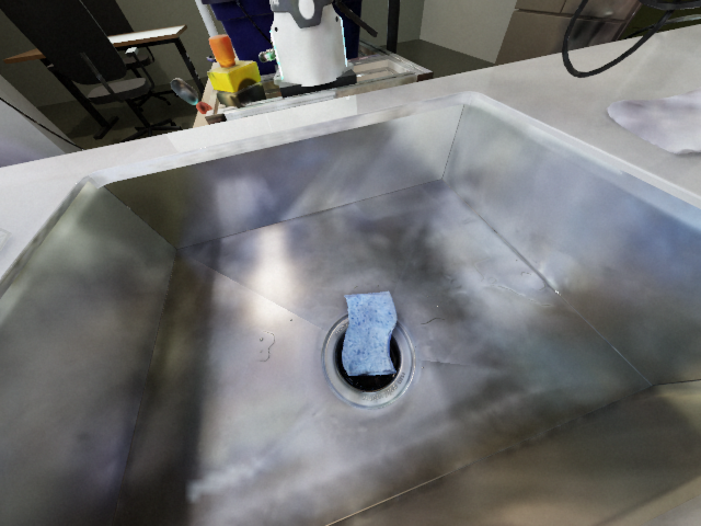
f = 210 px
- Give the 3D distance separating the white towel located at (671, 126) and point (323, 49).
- Roughly 52.6 centimeters.
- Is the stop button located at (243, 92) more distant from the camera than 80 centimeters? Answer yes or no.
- no
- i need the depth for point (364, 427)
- Depth: 23.8 centimeters.
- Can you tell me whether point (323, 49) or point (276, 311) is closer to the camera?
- Point (276, 311) is closest.
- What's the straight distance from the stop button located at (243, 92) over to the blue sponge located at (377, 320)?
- The distance is about 53.3 centimeters.
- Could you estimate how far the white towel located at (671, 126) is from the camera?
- 23.1 centimeters, roughly.
